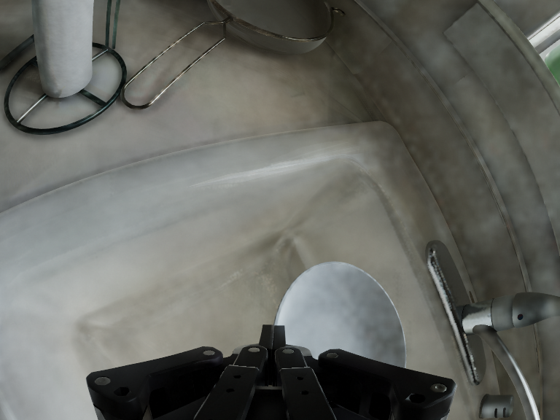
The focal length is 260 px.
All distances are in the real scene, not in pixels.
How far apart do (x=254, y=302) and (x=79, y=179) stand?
28.7 cm

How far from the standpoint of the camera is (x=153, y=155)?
0.18 m

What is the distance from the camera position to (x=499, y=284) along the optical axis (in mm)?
313

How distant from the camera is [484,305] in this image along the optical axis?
246 mm

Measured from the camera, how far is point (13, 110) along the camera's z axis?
0.421 feet

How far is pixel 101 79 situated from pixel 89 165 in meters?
0.09

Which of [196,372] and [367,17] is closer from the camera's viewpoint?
[196,372]

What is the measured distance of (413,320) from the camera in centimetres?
29.6

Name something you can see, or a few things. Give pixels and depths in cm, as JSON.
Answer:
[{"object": "paper towel roll", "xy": [65, 17], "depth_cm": 9.7}, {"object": "tap spout", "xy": [483, 330], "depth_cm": 23.2}, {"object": "faucet", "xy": [522, 316], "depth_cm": 18.8}, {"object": "air gap cap", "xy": [488, 406], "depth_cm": 23.7}, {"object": "wire paper towel holder", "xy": [33, 130], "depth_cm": 13.2}, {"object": "round kitchen utensil", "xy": [269, 27], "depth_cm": 32.5}]

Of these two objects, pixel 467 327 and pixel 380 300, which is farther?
pixel 467 327

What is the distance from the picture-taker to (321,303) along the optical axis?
0.21 meters

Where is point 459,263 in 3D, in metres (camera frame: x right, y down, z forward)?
(0.266, 0.079, 0.318)

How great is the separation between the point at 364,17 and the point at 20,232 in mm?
524

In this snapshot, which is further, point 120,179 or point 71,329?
point 71,329

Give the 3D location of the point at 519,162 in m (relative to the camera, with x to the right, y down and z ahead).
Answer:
(0.350, -0.070, 0.264)

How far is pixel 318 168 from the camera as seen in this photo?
0.25 meters

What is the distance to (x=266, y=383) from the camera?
0.10 m

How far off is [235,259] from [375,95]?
347mm
